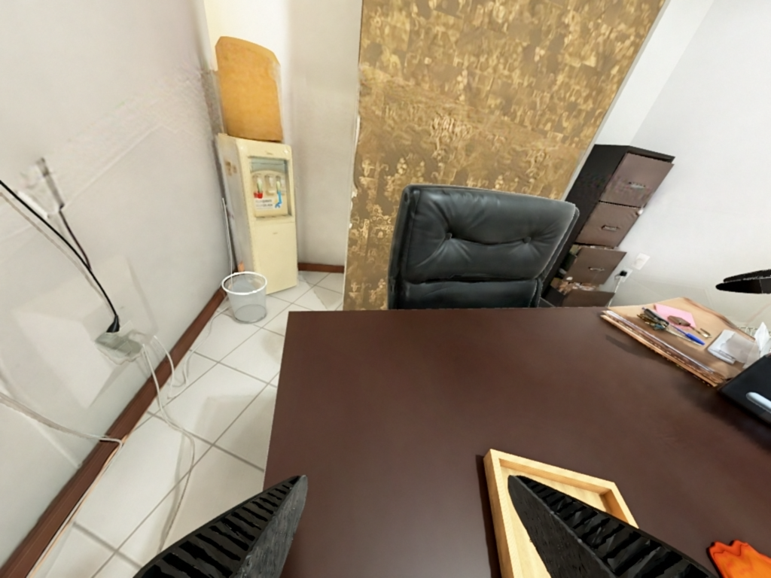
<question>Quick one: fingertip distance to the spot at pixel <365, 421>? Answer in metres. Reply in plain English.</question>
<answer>Estimated at 0.237 metres.</answer>
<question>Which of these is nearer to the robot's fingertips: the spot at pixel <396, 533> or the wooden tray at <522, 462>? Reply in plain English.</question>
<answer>That's the spot at pixel <396, 533>.</answer>
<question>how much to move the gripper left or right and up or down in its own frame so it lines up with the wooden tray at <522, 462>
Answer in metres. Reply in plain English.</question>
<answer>The gripper should go 0.158 metres right and 0.123 metres down.</answer>
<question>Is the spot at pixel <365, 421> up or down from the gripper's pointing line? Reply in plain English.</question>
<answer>In the gripper's own frame, pointing straight at the spot at pixel <365, 421> requires the gripper to move down.</answer>
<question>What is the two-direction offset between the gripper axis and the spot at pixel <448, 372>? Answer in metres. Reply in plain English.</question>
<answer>The sideways and vertical offset from the gripper's axis to the spot at pixel <448, 372> is 0.103 metres right and 0.058 metres down.</answer>
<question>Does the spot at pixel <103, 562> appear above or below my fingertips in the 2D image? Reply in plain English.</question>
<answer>The spot at pixel <103, 562> appears below the fingertips in the 2D image.</answer>
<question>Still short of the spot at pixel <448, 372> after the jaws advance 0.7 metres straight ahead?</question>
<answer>Nope</answer>
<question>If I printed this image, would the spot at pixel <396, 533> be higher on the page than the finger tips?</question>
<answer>Nope.</answer>
